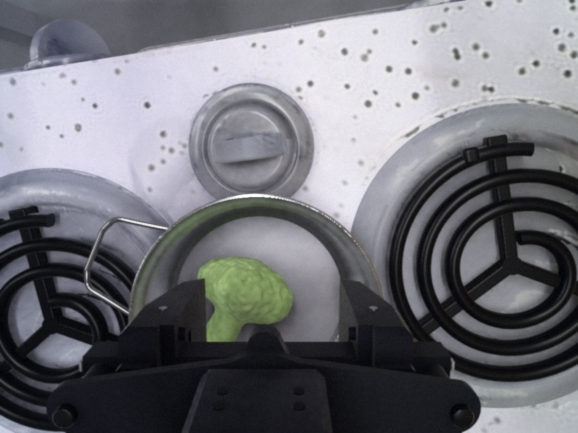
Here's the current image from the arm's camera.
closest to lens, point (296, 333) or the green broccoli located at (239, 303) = the green broccoli located at (239, 303)
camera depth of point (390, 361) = 13.3 cm
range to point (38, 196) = 22.8 cm
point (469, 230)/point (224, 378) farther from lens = point (469, 230)
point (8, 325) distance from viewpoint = 23.8 cm
